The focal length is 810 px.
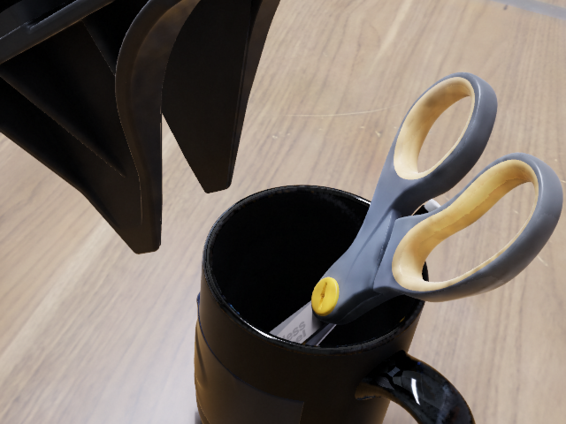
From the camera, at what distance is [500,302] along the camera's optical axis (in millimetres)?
468

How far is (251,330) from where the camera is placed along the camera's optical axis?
29.7 centimetres

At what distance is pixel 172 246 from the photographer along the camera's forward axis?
47.2cm

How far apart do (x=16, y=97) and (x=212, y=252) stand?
10.7cm

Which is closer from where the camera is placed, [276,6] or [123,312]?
[276,6]

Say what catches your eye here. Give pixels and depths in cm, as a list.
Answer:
- scissors (402, 235): 30.7 cm

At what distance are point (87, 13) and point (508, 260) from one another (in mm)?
152

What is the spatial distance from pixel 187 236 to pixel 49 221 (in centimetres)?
8.0

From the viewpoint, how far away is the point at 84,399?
1.292 feet

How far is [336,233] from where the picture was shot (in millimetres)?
372

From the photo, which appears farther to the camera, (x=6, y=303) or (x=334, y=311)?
(x=6, y=303)

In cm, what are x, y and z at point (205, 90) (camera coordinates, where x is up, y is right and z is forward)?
(4.0, -2.6, 27.0)

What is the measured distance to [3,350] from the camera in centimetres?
40.9

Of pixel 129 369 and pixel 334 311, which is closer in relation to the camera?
pixel 334 311

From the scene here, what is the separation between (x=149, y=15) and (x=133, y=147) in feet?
0.187

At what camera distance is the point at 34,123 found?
249 mm

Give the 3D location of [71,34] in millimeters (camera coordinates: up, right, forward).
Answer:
(48, -57, 219)

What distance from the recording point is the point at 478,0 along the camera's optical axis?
2.382 ft
